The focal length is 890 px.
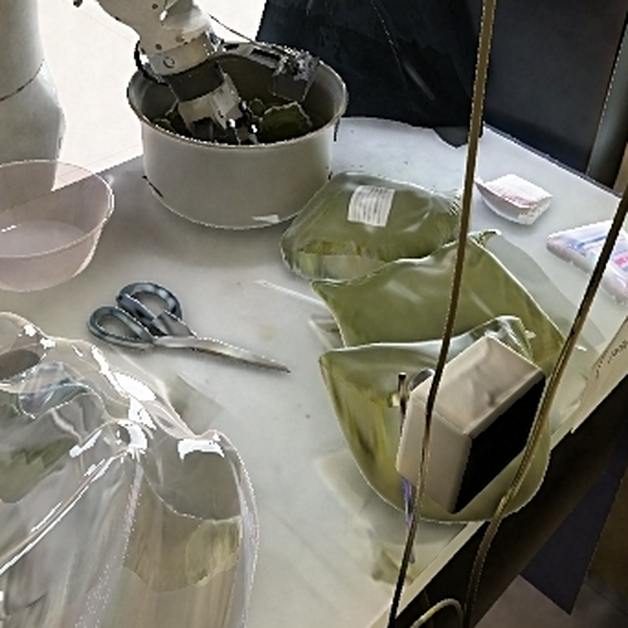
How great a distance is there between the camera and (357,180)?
3.227 feet

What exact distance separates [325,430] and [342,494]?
0.220 ft

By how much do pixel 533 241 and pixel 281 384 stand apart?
363 mm

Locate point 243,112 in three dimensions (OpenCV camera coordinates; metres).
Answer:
(-0.079, -0.226, 1.004)

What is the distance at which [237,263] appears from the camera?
38.73 inches

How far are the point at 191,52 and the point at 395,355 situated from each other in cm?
39.3

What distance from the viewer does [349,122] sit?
120.6 centimetres

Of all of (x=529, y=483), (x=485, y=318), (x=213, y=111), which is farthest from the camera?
(x=213, y=111)

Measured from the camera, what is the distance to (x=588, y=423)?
1.120 m

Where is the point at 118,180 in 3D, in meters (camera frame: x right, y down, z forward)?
(-0.226, -0.159, 1.082)

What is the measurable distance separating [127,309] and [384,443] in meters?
0.322

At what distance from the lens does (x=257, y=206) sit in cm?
98.2

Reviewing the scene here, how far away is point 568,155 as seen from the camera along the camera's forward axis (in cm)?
116.2

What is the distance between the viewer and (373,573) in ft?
2.391

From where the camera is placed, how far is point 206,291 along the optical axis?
95.1 centimetres

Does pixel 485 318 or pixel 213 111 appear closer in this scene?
pixel 485 318

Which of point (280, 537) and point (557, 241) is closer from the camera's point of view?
point (280, 537)
